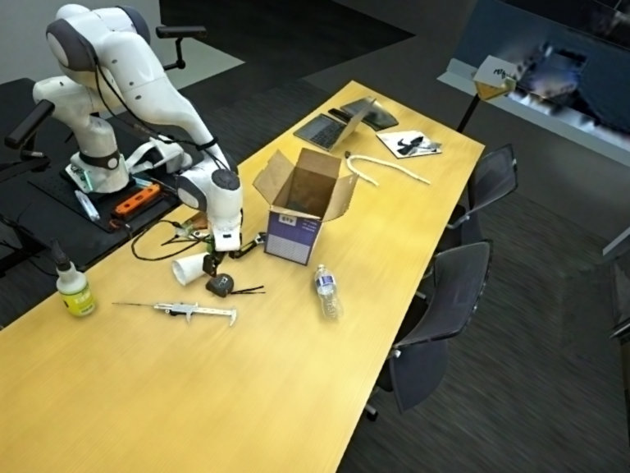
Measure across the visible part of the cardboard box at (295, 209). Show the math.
Physical size ≈ 39.9 cm
Opposite edges: (280, 257), (314, 150)
Apparent size = √((314 - 280)² + (257 - 150)²) = 112 px
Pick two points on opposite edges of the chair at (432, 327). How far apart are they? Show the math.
Physical size ≈ 65.9 cm
Opposite edges: (397, 406), (472, 242)
Apparent size = √((472 - 397)² + (406 - 242)²) = 180 px
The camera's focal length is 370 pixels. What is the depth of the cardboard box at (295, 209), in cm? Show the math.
Depth = focal length × physical size / apparent size = 370 × 39.9 / 112 = 131.8 cm
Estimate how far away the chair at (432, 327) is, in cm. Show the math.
Depth = focal length × physical size / apparent size = 370 × 65.9 / 180 = 135.5 cm
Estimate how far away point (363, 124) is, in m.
2.153
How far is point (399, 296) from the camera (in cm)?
131.4
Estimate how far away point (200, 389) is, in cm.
96.0
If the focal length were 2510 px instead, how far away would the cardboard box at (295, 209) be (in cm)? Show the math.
Depth = focal length × physical size / apparent size = 2510 × 39.9 / 112 = 894.2 cm
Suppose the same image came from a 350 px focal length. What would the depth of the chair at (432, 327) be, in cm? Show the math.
Depth = focal length × physical size / apparent size = 350 × 65.9 / 180 = 128.1 cm
